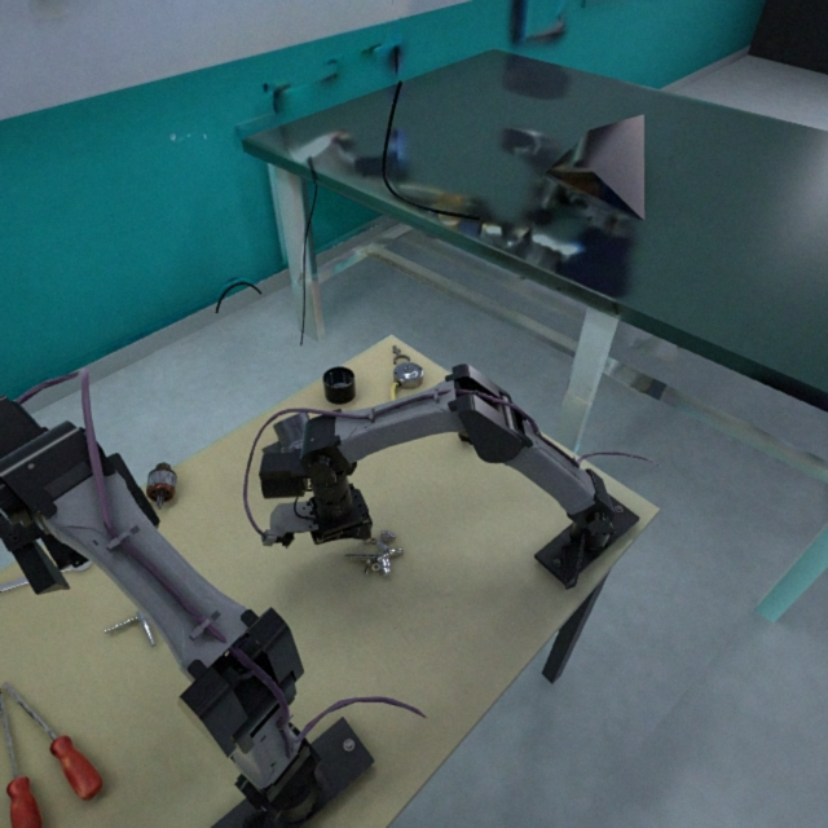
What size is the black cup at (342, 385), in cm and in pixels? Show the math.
Real size ≈ 7.0 cm
Opposite edges: (323, 385), (355, 385)
Size in pixels = 355 − 323 = 32 px
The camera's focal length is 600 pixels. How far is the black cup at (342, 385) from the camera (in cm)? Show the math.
Depth = focal length × real size ÷ size in pixels = 600 × 7.0 ÷ 32 = 131.2 cm
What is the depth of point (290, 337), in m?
2.726
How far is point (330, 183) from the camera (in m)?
2.044
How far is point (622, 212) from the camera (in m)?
1.840
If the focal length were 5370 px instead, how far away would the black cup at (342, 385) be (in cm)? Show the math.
Depth = focal length × real size ÷ size in pixels = 5370 × 7.0 ÷ 32 = 1174.7 cm
